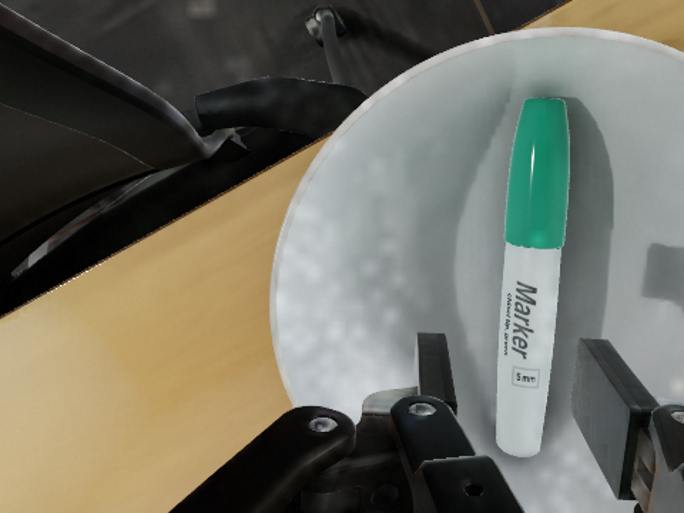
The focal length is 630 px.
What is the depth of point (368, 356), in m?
0.257
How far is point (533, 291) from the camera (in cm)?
23.4
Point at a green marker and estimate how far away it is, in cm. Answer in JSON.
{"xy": [527, 348], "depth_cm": 23.9}
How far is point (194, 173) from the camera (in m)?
0.601
